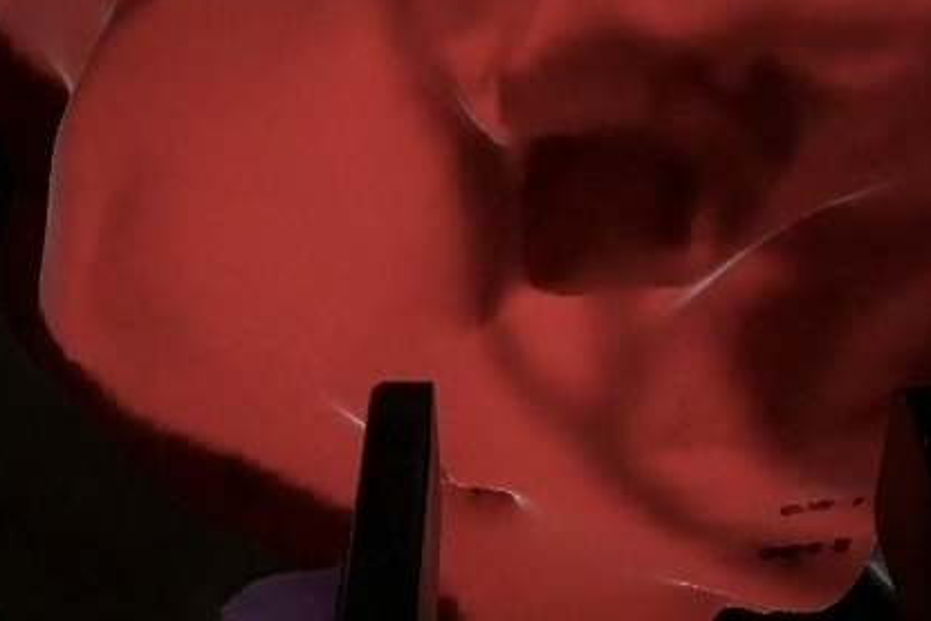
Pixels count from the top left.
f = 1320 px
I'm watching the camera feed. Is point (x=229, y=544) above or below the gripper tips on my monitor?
In the image, point (x=229, y=544) is below the gripper tips.
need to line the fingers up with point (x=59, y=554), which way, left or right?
Hmm, left.
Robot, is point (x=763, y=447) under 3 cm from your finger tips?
no
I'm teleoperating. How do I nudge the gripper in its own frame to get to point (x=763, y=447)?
You'd move 0.022 m right, 0.036 m down and 0.038 m forward.
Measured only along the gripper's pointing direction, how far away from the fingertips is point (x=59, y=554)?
Around 0.177 m to go.
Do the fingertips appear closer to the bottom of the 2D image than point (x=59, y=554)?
No.
